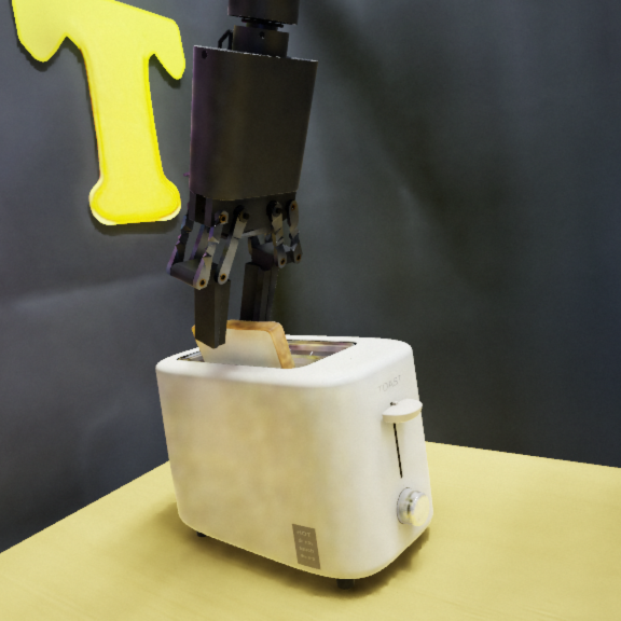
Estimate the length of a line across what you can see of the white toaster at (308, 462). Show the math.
Physical span ≈ 23.0 cm
Endpoints: (172, 481), (425, 447)
Apparent span = √((425 − 172)² + (481 − 447)²) = 255 px
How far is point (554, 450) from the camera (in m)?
1.10
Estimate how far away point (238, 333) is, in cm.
49.3
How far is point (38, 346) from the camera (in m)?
0.73
